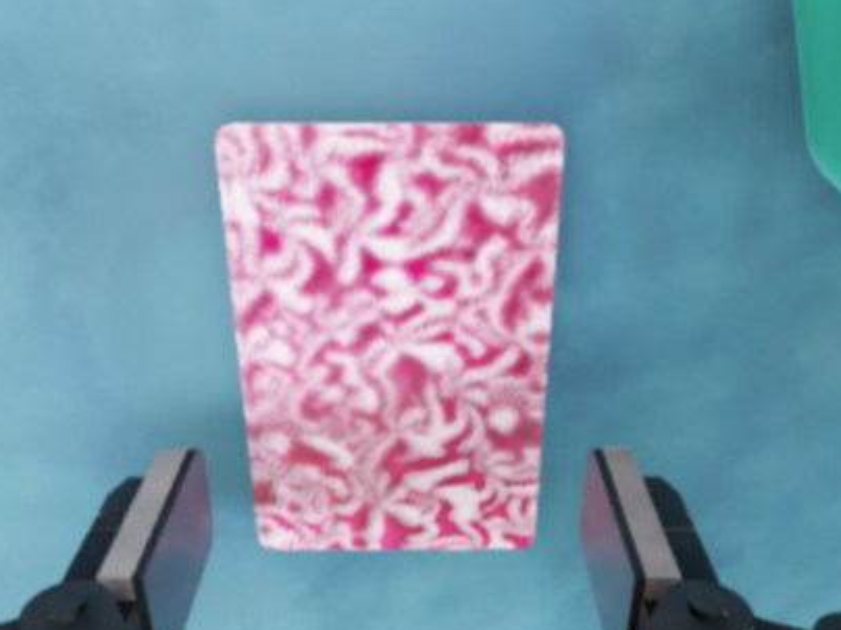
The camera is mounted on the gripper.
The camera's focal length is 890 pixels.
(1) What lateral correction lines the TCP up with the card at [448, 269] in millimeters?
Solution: 9 mm to the right
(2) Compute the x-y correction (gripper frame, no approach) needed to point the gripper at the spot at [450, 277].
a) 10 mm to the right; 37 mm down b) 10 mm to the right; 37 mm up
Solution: b
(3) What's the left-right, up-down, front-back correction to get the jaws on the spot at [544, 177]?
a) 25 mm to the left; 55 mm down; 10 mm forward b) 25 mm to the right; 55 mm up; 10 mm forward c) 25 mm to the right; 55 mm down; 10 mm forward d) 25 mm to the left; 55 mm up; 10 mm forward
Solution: b
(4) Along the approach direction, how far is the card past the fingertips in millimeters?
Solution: 10 mm
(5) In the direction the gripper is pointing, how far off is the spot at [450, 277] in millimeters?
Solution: 10 mm
